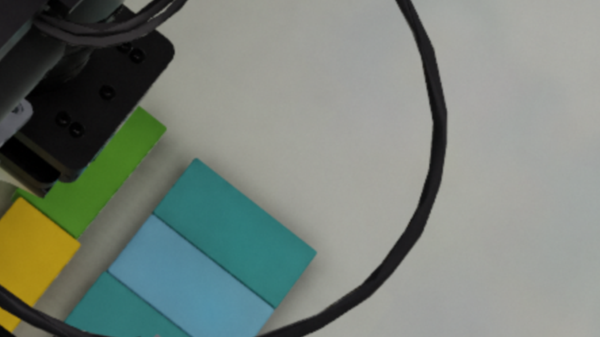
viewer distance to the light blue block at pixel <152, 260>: 1.023 metres.
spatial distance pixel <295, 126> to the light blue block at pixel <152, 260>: 0.095 metres.
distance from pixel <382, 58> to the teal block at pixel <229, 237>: 0.116 metres.
